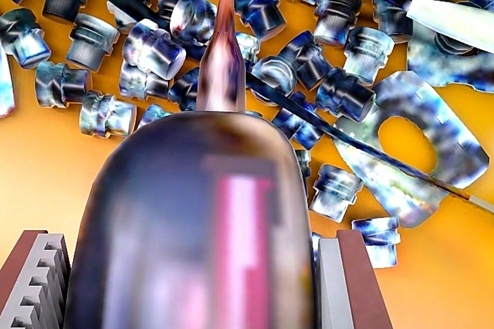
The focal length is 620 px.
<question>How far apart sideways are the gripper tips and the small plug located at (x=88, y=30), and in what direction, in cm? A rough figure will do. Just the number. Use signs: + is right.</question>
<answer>-5</answer>
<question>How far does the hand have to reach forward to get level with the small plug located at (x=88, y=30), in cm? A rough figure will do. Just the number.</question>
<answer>14</answer>
